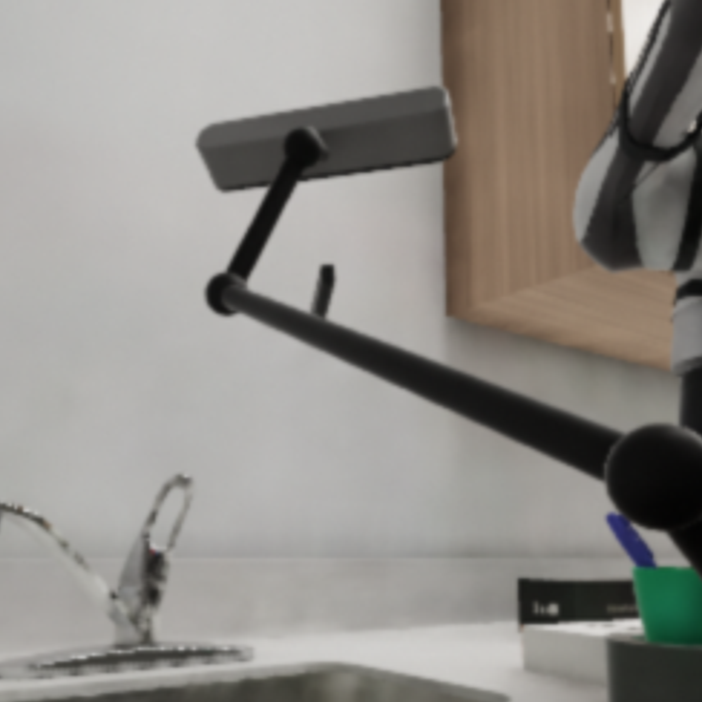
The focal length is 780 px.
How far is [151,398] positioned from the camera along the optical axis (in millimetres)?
956

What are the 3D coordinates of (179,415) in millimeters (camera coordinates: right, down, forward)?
(-216, 85, 975)

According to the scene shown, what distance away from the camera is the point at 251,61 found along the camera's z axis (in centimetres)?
116.0

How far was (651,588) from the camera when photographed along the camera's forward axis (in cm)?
55.1

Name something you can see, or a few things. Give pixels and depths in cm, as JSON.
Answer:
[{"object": "faucet", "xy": [53, 668], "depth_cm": 65.4}, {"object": "tap lever", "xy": [136, 576], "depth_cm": 73.0}, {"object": "tap spout", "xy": [84, 579], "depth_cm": 67.2}, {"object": "tape roll", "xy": [640, 671], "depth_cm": 52.3}]

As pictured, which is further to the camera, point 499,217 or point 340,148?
point 499,217

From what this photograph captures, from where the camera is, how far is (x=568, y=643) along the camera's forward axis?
2.236ft

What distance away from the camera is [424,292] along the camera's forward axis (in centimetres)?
128.4

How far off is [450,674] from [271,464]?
0.423 meters

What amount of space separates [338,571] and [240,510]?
0.168 m

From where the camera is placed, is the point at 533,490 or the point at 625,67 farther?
the point at 533,490

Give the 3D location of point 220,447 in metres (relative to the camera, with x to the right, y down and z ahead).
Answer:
(-0.169, 0.128, 1.000)

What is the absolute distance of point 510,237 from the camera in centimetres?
121.5

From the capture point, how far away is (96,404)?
91.3 centimetres

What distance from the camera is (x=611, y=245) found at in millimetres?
574

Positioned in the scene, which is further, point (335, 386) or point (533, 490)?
point (533, 490)

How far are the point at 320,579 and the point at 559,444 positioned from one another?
881 millimetres

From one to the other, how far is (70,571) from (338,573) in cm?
46.4
